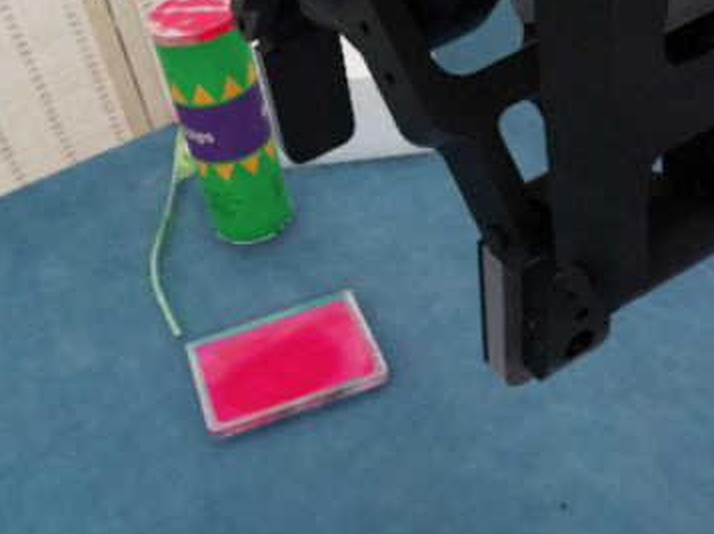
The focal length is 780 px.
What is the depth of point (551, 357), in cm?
13.9
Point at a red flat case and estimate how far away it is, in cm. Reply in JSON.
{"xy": [257, 353], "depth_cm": 56.8}
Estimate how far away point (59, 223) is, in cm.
76.0
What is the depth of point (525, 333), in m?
0.143
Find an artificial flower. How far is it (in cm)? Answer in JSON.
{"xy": [181, 159], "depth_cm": 78.3}
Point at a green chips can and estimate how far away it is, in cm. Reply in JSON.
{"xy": [203, 73], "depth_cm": 56.6}
